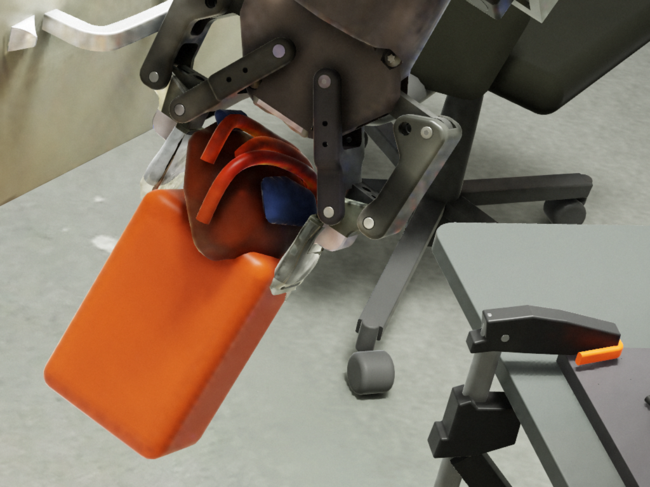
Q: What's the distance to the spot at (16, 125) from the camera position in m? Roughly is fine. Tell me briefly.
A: The spot at (16, 125) lies at roughly 0.8 m from the camera.
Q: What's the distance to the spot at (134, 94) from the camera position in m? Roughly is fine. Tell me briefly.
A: The spot at (134, 94) lies at roughly 0.9 m from the camera.
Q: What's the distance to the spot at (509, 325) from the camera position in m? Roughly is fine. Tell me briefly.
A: The spot at (509, 325) lies at roughly 1.2 m from the camera.
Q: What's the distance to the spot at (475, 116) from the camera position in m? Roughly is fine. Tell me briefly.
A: The spot at (475, 116) lies at roughly 2.6 m from the camera.
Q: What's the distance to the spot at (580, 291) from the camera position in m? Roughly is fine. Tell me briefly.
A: The spot at (580, 291) lies at roughly 1.3 m from the camera.
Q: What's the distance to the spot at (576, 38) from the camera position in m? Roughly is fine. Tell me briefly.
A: The spot at (576, 38) lies at roughly 2.4 m from the camera.
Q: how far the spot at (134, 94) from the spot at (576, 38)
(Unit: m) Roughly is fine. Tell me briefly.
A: Going straight from the spot at (134, 94) to the spot at (576, 38) covers 1.6 m.
